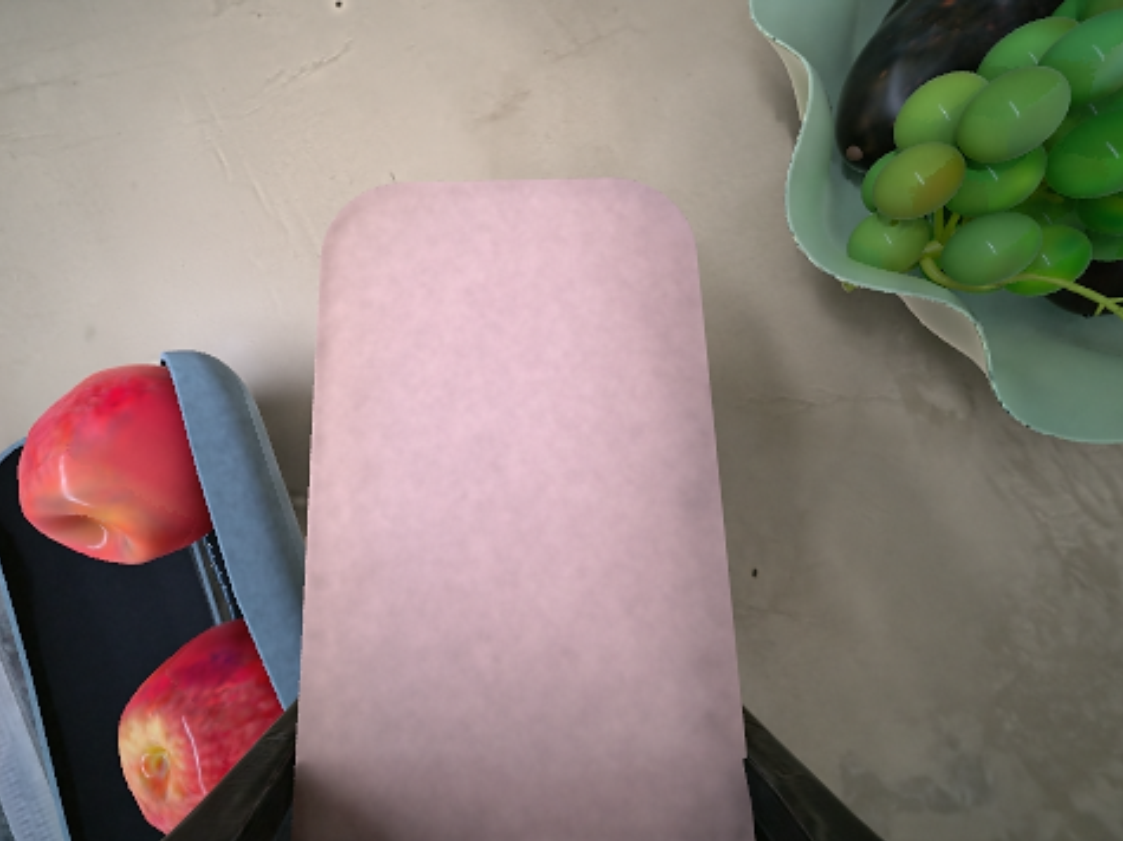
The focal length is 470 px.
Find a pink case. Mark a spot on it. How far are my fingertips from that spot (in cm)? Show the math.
Where the fingertips would meet: at (514, 704), depth ≈ 9.3 cm
Pink case: at (530, 492), depth ≈ 7.7 cm
Forward = object depth - fingertip depth = 7.7 - 9.3 = -1.6 cm
Right of the fingertips ≈ 0.2 cm
Down from the fingertips ≈ -4.4 cm
Straight-line distance = sqrt(forward^2 + right^2 + down^2) = sqrt((-1.6)^2 + 0.2^2 + (-4.4)^2) = 4.7 cm
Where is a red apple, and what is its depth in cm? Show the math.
Position in the image: (126, 435)
Opposite edges: (80, 382), (130, 564)
Apparent size = sqrt((130 - 80)^2 + (564 - 382)^2) = 189 px
True size ≈ 5.4 cm
Distance from the camera = focal length * true size / apparent size = 470 * 5.4 / 189 = 13.4 cm
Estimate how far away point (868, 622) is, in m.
0.18
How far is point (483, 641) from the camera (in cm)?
7.3
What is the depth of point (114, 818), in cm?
16.0
